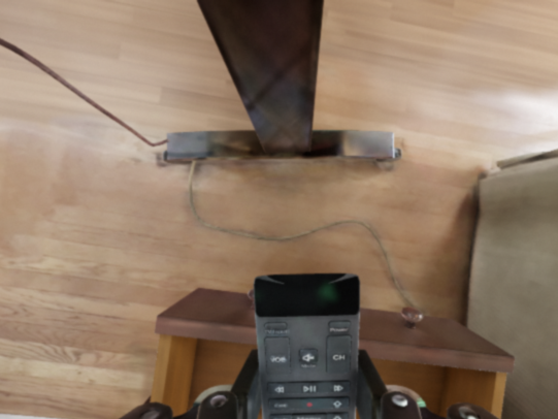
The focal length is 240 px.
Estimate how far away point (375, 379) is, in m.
0.094
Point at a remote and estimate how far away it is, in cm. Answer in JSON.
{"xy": [315, 333], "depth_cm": 9.8}
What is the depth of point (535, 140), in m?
0.806
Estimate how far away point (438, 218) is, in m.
0.788
